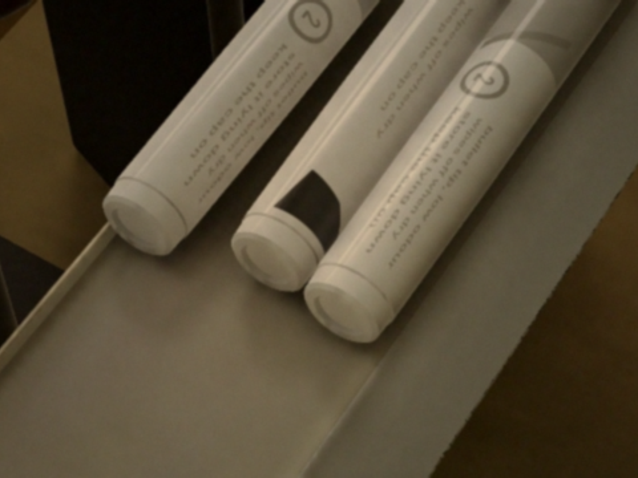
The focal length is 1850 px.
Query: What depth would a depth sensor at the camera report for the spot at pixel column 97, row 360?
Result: 12.9 in.
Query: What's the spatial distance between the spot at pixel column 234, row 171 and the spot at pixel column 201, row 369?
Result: 1.5 in.
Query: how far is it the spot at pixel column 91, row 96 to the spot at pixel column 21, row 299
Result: 7.1 in.
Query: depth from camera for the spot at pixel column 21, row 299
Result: 44.8 in.
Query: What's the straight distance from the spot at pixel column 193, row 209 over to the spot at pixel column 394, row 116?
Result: 1.6 in.
